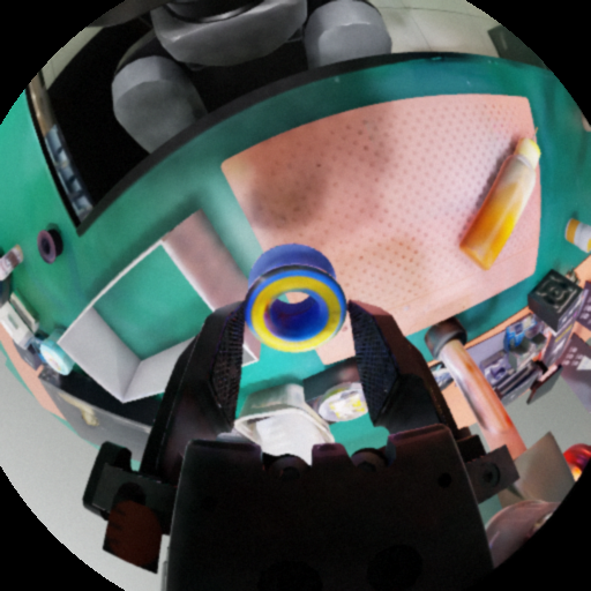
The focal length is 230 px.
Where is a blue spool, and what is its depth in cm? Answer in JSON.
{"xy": [274, 276], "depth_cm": 8.9}
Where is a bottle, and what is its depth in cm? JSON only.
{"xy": [508, 188], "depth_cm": 10.4}
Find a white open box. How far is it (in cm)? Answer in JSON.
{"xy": [89, 351], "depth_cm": 15.6}
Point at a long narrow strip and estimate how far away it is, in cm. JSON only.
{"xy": [80, 199], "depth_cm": 12.7}
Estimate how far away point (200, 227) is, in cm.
12.9
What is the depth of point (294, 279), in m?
0.09
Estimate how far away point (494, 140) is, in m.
0.11
